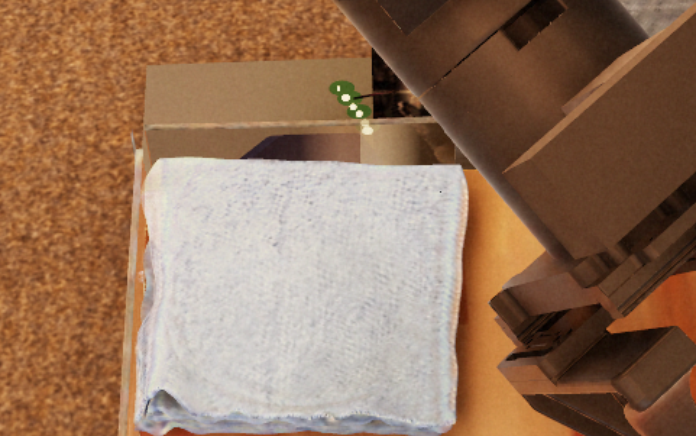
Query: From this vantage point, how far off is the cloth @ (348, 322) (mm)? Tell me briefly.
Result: Approximately 572 millimeters.
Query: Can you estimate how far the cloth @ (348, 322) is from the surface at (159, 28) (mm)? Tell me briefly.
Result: roughly 831 millimeters
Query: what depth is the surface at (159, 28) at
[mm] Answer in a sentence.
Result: That's 1371 millimeters.
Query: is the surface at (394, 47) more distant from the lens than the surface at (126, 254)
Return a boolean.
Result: False
